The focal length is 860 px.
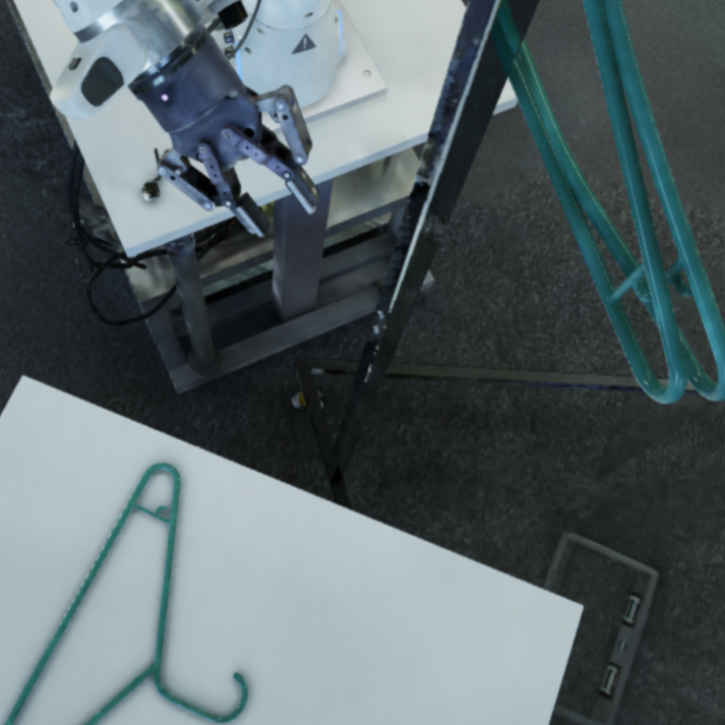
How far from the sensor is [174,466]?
1.05 metres

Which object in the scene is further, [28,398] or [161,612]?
[28,398]

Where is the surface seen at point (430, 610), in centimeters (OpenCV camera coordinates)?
(8.0, 29.5, 102.6)

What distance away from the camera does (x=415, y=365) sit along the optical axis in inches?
68.41

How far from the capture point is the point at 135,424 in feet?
3.48

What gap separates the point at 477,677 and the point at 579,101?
157.7cm

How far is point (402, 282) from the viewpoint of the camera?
728 millimetres

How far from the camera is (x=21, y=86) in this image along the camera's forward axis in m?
2.02

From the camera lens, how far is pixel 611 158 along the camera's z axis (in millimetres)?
2111

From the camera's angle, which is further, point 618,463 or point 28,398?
point 618,463

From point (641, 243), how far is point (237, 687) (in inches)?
30.13

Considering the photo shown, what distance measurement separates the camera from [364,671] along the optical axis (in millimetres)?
997

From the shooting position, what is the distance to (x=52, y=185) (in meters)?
1.95

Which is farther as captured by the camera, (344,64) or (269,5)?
(344,64)

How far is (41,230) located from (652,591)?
5.022 ft

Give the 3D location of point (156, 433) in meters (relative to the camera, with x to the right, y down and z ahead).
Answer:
(-0.257, 0.089, 1.059)

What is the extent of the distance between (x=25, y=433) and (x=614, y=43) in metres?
0.87
